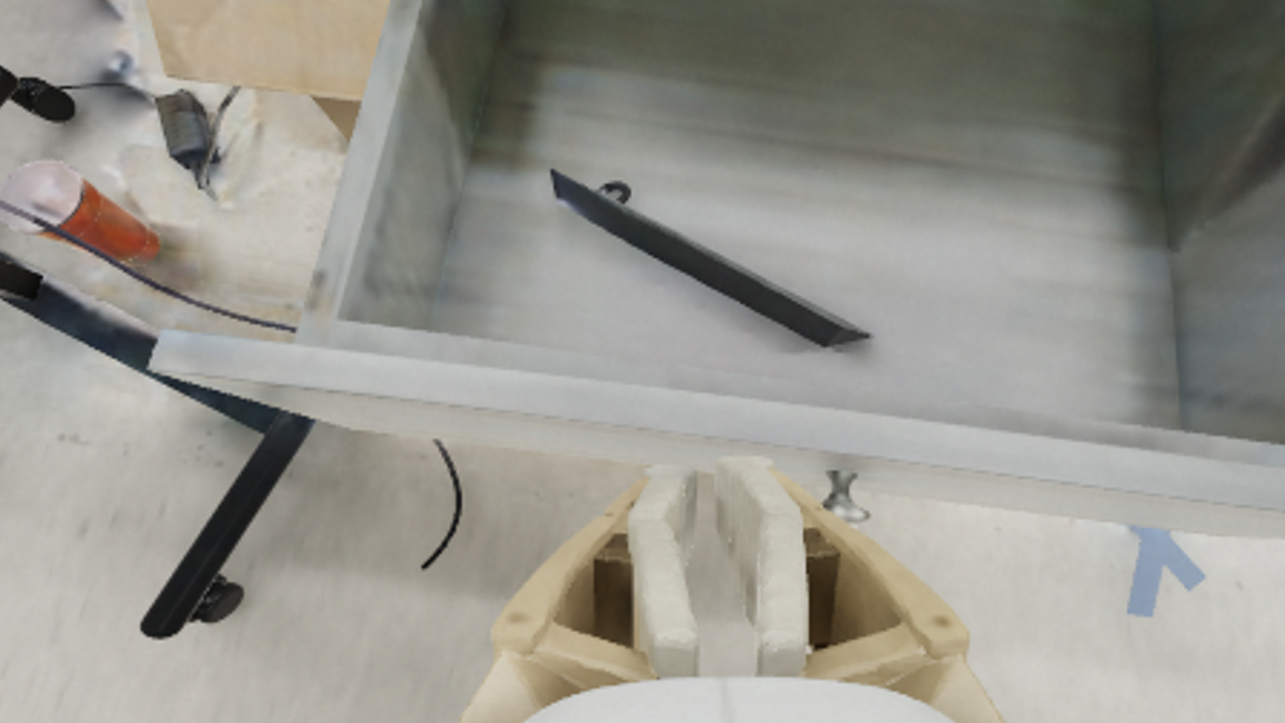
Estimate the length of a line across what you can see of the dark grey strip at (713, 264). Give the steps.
Actual span ≈ 21.3 cm
Edge pixels: (551, 169), (845, 341)
Span in the image = √((845 - 551)² + (341 - 169)²) = 341 px
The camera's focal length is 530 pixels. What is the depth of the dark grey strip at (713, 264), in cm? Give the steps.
Distance from the camera = focal length · actual span / span in the image = 530 · 21.3 / 341 = 33.1 cm
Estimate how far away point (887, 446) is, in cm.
21.7
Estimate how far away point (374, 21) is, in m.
0.461
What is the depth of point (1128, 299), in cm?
36.9
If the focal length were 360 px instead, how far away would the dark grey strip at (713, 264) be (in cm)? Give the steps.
Distance from the camera = focal length · actual span / span in the image = 360 · 21.3 / 341 = 22.5 cm
